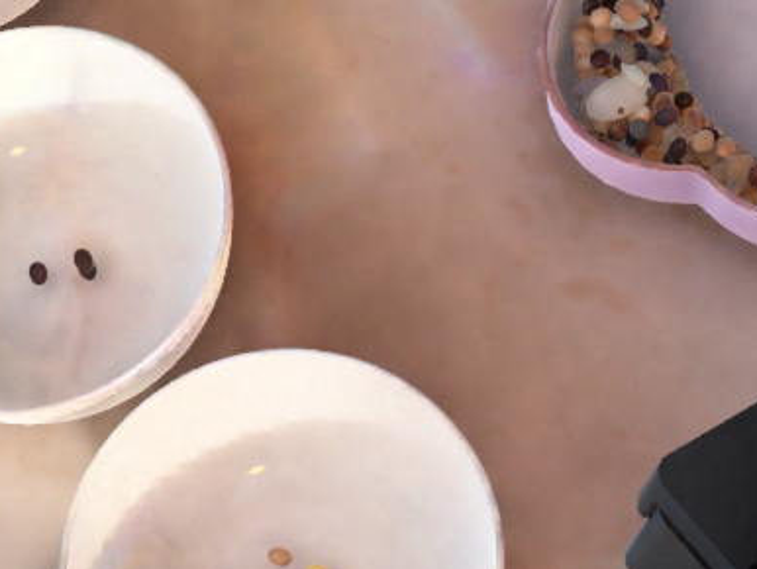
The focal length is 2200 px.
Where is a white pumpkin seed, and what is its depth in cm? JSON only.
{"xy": [634, 95], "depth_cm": 63.6}
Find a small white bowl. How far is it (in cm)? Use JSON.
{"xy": [32, 140], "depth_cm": 67.4}
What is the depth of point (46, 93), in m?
0.662
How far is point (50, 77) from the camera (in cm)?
65.6
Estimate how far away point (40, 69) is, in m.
0.654
